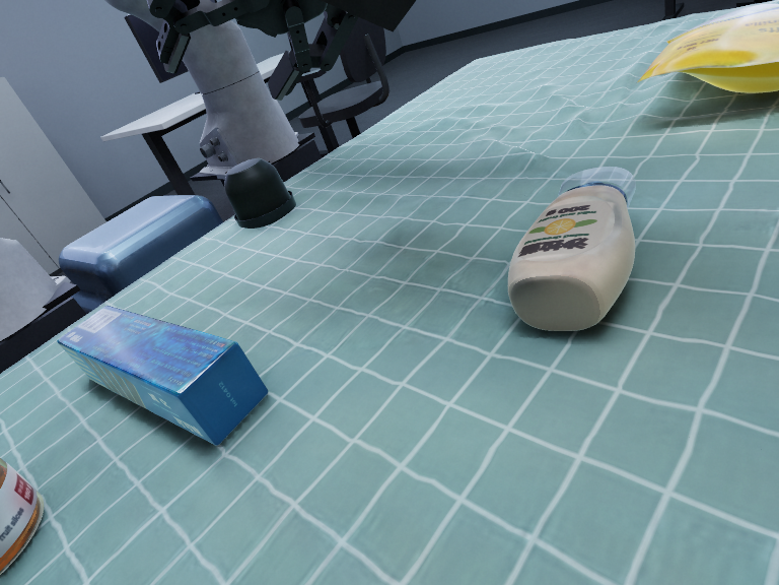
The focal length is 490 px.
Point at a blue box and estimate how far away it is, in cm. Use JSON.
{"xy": [204, 402], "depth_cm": 31.0}
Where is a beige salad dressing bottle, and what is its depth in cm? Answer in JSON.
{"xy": [594, 256], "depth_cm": 28.6}
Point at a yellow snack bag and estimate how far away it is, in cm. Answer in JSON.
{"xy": [748, 61], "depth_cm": 42.6}
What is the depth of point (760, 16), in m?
0.472
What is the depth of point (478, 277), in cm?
38.5
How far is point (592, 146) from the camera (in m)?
0.512
